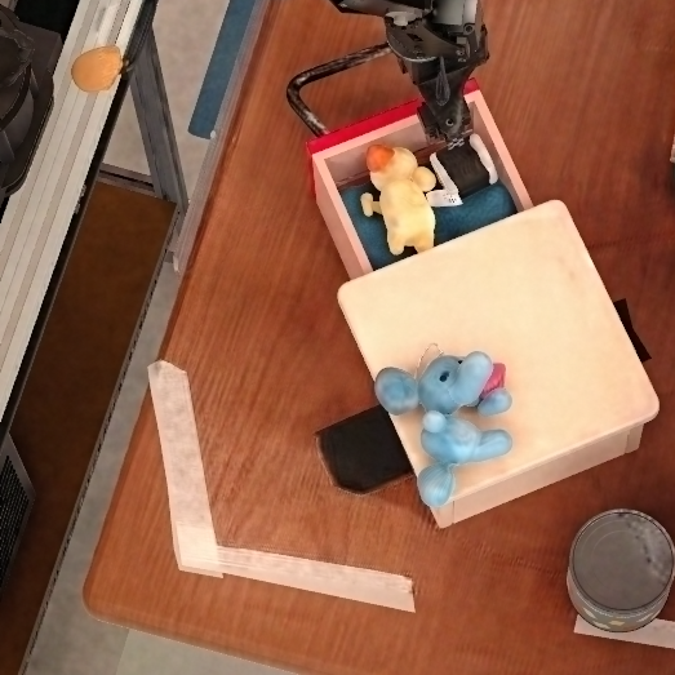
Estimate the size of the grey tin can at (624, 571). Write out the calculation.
True size ≈ 6.2 cm
Opposite edges: (569, 557), (670, 583)
Size in pixels = √((670 − 569)² + (583 − 557)²) = 104 px
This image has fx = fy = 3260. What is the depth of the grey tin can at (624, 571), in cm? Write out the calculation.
Depth = focal length × true size ÷ size in pixels = 3260 × 6.2 ÷ 104 = 194.3 cm
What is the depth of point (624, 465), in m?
2.018
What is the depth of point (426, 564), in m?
1.996
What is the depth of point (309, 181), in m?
2.074
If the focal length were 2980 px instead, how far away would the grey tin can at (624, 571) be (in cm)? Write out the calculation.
Depth = focal length × true size ÷ size in pixels = 2980 × 6.2 ÷ 104 = 177.7 cm
